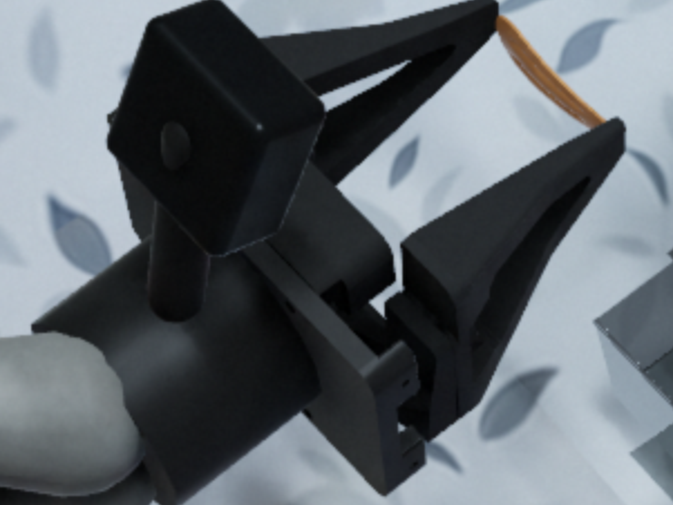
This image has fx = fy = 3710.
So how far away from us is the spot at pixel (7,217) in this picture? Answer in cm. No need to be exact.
113cm
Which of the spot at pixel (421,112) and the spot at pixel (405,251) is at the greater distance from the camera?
the spot at pixel (421,112)
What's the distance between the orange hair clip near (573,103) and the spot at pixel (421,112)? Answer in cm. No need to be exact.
21cm
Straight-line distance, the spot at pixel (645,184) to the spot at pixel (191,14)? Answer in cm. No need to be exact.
32cm
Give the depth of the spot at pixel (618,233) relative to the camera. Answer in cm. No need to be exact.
112cm
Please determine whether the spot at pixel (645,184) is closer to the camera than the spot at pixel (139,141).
no
